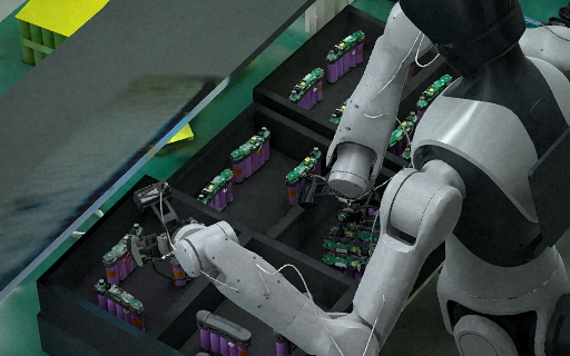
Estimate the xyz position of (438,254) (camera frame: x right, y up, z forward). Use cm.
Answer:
(32.5, -16.2, 433.6)

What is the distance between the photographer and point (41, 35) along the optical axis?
474.7 cm

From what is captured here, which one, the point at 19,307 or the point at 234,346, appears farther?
the point at 19,307

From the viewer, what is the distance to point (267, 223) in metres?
4.443

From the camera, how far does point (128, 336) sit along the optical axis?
3.965 m

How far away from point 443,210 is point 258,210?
87.1cm

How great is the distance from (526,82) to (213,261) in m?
0.660

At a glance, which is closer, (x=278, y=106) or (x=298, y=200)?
(x=298, y=200)

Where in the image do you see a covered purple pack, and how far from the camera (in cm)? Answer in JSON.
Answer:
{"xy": [235, 348], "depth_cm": 399.1}

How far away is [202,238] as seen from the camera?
12.058ft

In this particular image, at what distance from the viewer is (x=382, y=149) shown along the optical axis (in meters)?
4.072

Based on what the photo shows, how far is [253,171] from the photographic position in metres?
4.538

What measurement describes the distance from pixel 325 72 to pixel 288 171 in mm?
332

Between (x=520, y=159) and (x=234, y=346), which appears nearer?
(x=520, y=159)

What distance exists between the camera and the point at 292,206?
446.9cm

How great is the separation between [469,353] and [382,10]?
3.722ft

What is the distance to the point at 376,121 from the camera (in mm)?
4047

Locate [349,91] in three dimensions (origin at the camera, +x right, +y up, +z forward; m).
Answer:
(0.148, 0.200, 4.725)
